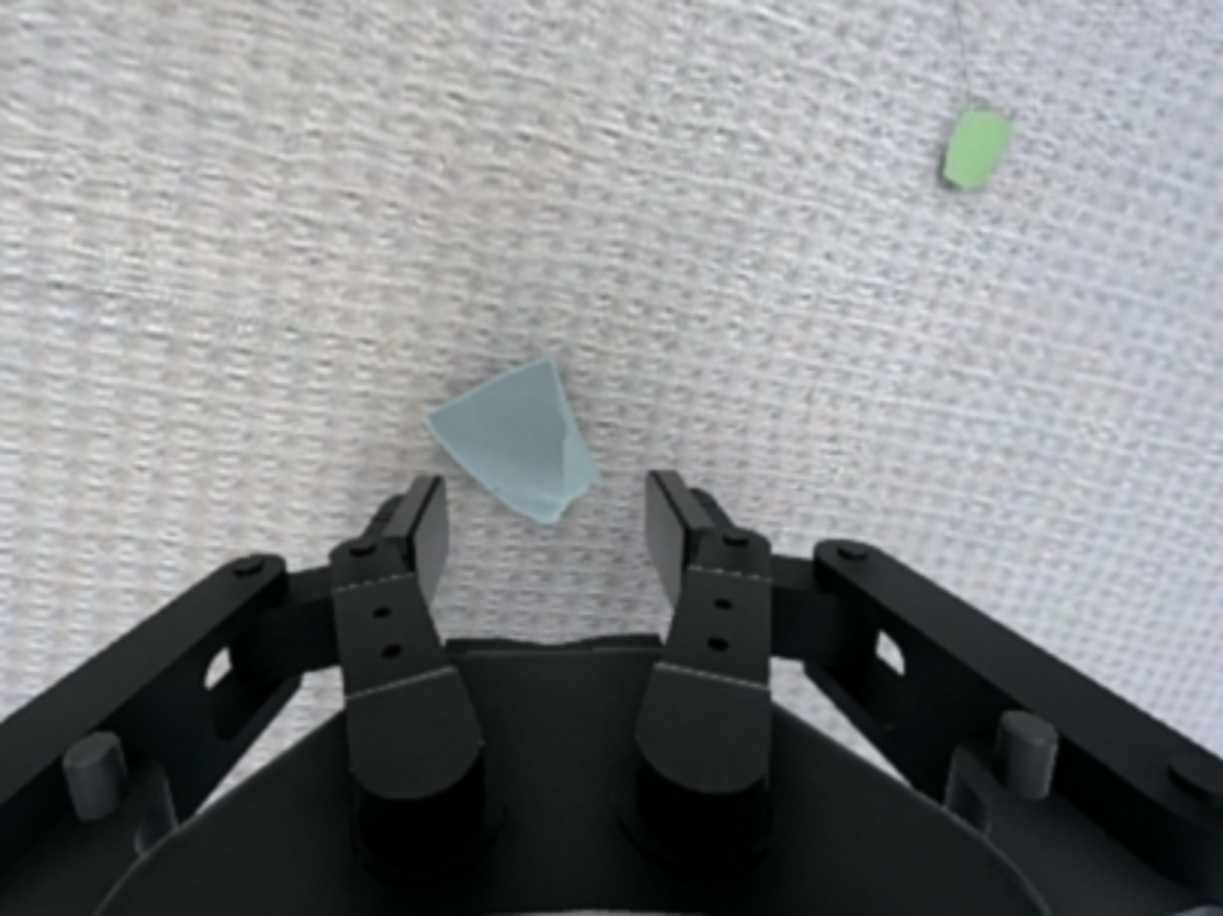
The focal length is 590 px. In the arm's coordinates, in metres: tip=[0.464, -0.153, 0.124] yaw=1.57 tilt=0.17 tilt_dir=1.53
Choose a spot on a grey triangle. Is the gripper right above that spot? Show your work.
Grey triangle: at (528, 474)
Going straight down, the gripper lands at: (531, 479)
Gap right in the picture ~ -0.001 m
Gap up in the picture ~ 0.002 m
Picture right, in the arm's axes = (cos(yaw), sin(yaw)) = (cos(1.57), sin(1.57)) = (0.001, 1.000)
Picture up, in the arm's axes = (-sin(yaw), cos(yaw)) = (-1.000, 0.001)
Move = gap right * picture right + gap up * picture up = -0.001 * (0.001, 1.000) + 0.002 * (-1.000, 0.001) = (-0.002, -0.001) m
Target = tip + move = (0.464, -0.153) + (-0.002, -0.001) = (0.462, -0.154) m
Length of the move = sqrt((-0.002)**2 + (-0.001)**2) = 0.002 m
Lined up (within 0.02 m)? 0.002 < 0.02, so yes
